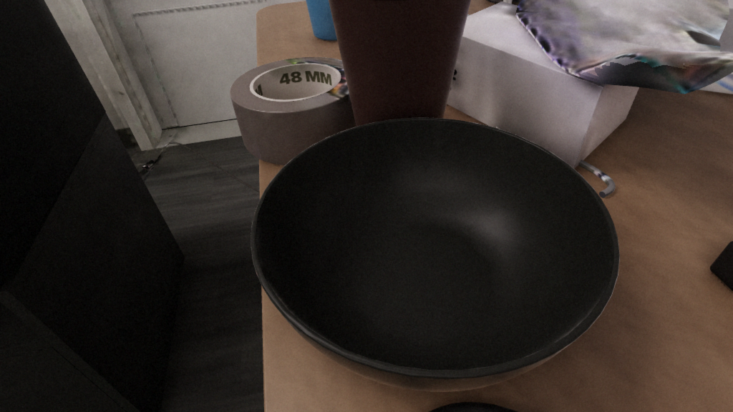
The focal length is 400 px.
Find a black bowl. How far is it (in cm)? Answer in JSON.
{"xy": [389, 253], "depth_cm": 25.0}
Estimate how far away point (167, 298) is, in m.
1.047
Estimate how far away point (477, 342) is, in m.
0.201
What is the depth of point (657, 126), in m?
0.344
